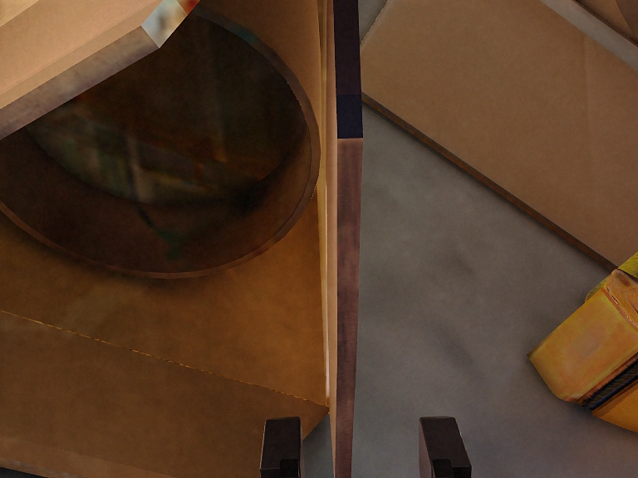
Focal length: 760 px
### Would you say the end effector should go up or down, in its camera view, to point directly at the point at (75, 99)?
It's up.

### Please estimate how far the point at (75, 99) lies ahead of the gripper tips along its pointing axis.
Estimated 5 in.

### Which way should the end effector shift to line up with the point at (243, 190), left or right?
Left.

### Relative to my gripper, is the point at (489, 163) on the left or the right?
Right, that's it.

### Operator question: is the point at (75, 99) to the gripper's left in this view?
Yep.

### Please report the distance between the lens and the point at (489, 163).
Around 21 in.

